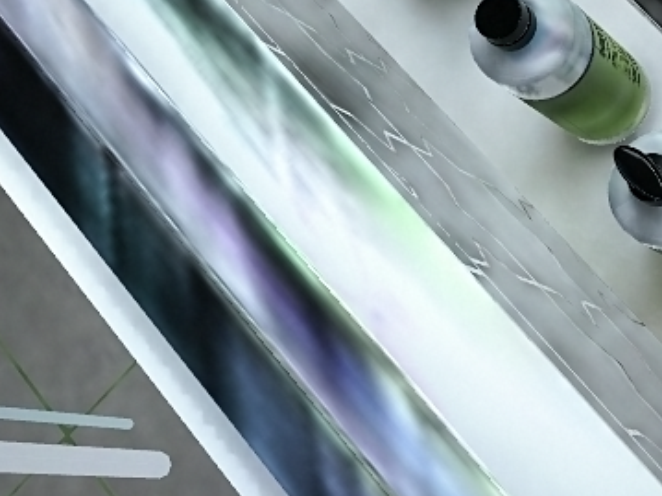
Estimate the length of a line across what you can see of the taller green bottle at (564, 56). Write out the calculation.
Physical size ≈ 6.1 cm
Opposite edges: (529, 106), (591, 20)
Size in the image = √((591 − 529)² + (106 − 20)²) = 106 px
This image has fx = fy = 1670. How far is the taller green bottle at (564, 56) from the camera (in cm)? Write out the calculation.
Distance from the camera = focal length × physical size / size in the image = 1670 × 6.1 / 106 = 96.1 cm
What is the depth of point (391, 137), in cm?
86.7
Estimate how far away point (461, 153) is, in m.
1.023
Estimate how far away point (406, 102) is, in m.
1.017
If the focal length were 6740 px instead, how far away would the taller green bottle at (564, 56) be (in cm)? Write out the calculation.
Distance from the camera = focal length × physical size / size in the image = 6740 × 6.1 / 106 = 387.9 cm
